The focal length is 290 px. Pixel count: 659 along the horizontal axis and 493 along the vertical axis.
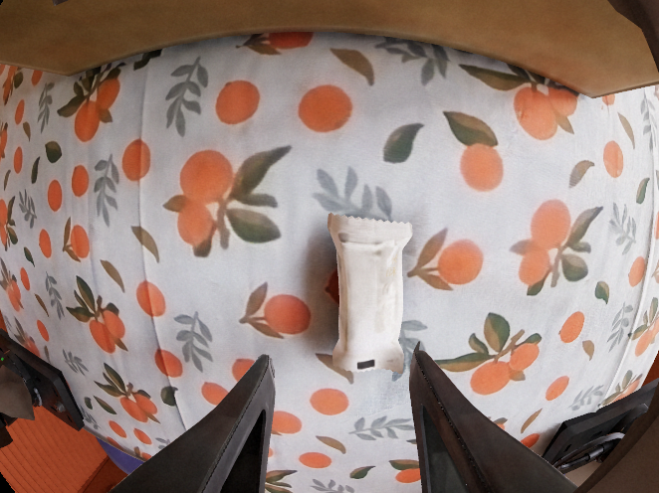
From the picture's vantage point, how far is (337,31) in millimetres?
95

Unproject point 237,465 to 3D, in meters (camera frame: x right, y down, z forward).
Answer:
(-0.031, 0.072, 0.072)

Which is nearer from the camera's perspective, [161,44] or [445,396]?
[445,396]

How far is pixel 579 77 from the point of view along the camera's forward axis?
76 mm

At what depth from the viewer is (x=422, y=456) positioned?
7.2 cm

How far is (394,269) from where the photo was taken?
0.108 metres

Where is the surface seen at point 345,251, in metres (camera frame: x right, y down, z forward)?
(0.006, 0.002, 0.109)

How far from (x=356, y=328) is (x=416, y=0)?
124 millimetres

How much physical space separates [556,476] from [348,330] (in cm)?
9.2

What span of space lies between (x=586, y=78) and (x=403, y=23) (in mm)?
89

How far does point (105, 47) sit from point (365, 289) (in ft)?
0.551

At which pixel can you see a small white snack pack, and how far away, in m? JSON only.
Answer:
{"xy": [379, 269], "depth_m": 0.106}

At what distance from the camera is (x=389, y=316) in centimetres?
11.1

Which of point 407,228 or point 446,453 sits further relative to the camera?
point 407,228

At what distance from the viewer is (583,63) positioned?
0.065 metres

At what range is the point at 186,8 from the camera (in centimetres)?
6.9

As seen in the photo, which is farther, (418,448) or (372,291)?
(372,291)

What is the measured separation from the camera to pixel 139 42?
88 mm
